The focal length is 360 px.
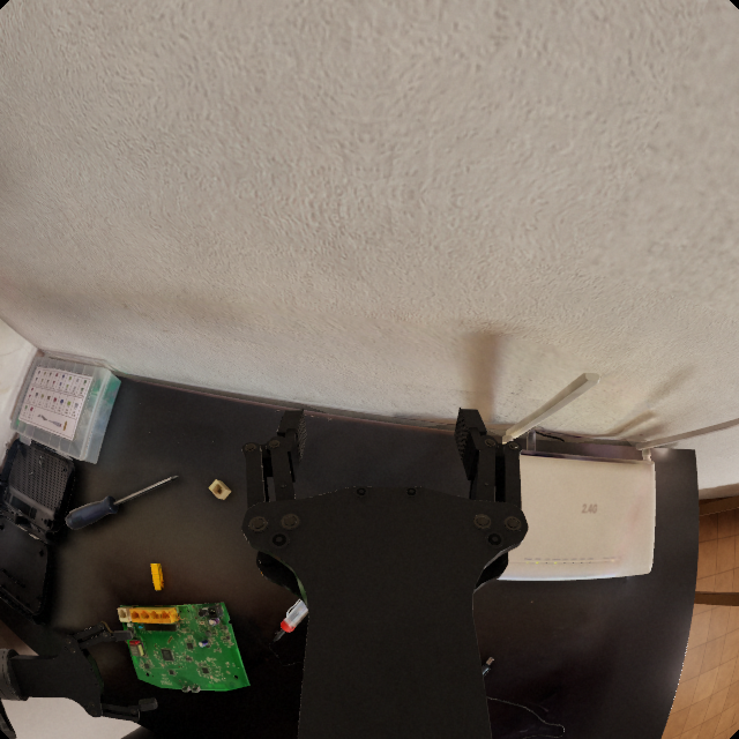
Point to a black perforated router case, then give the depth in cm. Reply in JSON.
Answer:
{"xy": [39, 494], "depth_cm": 32.3}

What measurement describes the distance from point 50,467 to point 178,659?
31.5 cm

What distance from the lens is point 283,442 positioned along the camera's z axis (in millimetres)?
139

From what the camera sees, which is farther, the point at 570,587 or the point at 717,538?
the point at 717,538

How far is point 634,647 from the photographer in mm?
240

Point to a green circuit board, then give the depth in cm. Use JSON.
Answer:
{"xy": [188, 649], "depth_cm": 26.1}

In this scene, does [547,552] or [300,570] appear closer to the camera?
[300,570]

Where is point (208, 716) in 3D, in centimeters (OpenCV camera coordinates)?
(-17.7, 38.0, 22.7)

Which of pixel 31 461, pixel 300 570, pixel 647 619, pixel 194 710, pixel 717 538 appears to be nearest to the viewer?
pixel 300 570

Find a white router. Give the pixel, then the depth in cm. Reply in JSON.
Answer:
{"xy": [591, 521], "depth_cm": 28.4}

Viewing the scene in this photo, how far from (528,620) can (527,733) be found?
0.499 feet

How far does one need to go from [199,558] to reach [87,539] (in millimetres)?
173

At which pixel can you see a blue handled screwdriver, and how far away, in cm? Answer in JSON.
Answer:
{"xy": [87, 515], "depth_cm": 30.4}

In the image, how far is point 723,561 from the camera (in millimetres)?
800

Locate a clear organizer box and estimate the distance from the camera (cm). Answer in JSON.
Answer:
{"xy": [72, 402], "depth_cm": 35.2}

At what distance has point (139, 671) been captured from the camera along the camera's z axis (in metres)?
0.240

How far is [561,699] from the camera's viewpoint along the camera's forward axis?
226mm

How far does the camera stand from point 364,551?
9.2cm

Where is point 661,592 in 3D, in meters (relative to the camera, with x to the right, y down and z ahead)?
(0.352, 0.270, 0.265)

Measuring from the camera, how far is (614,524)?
0.917ft

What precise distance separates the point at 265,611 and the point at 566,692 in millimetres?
343

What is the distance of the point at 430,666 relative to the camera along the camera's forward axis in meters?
0.062
